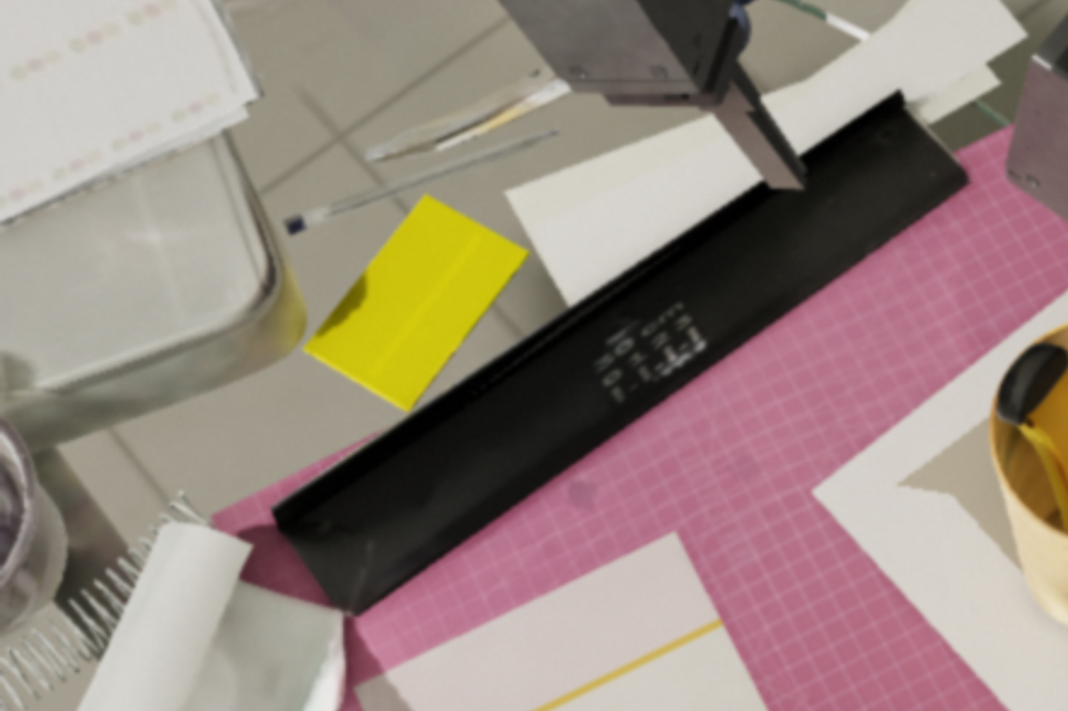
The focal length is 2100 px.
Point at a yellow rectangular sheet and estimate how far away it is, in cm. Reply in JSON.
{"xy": [414, 291], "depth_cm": 95.0}
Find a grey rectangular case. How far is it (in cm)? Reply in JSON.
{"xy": [112, 257], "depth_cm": 92.4}
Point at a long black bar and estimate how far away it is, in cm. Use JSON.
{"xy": [658, 334], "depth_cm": 93.1}
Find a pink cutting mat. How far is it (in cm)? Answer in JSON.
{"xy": [982, 259], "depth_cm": 93.9}
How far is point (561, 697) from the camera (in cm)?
86.6
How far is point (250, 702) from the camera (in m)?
0.870
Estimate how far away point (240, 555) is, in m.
0.843
